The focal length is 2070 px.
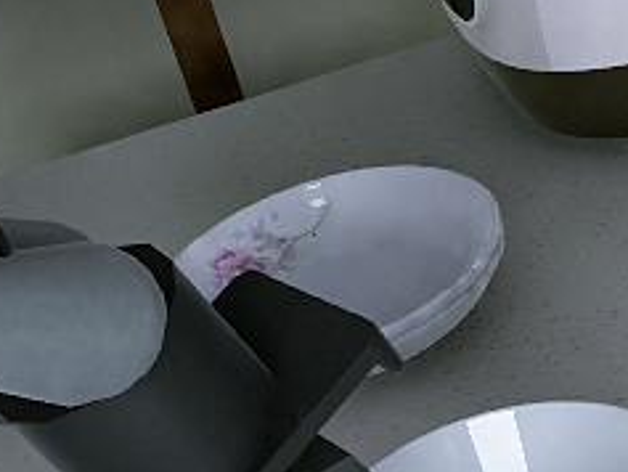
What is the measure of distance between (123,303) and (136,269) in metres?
0.01

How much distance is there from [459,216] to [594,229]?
5.8 cm

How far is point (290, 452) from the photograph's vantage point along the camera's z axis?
506 mm

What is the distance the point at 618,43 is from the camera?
0.91m

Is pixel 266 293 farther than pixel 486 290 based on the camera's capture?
No

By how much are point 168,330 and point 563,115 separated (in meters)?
0.49

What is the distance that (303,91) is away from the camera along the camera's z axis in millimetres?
1118

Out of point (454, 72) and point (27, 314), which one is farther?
point (454, 72)

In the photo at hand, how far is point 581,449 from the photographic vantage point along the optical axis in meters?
0.64

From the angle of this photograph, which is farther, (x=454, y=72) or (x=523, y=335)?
(x=454, y=72)

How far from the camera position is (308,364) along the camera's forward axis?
1.708 ft

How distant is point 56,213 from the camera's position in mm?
1076

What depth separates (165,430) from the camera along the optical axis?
0.49 meters

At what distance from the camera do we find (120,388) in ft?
1.57

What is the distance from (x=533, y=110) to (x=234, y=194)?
159mm

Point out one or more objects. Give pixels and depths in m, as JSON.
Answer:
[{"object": "white flower plate", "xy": [412, 338], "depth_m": 0.808}]

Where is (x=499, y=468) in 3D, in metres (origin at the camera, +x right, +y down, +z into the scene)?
(0.058, 0.072, 0.649)

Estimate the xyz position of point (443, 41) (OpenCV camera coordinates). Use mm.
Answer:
(69, -104, 1120)
